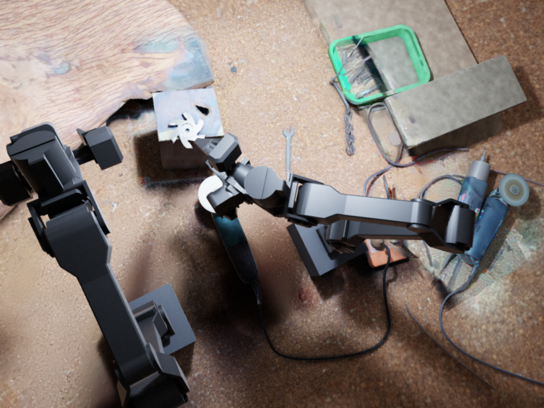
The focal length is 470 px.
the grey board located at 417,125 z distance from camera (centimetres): 120.6
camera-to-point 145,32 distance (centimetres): 105.4
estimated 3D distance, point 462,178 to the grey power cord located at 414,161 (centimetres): 16.9
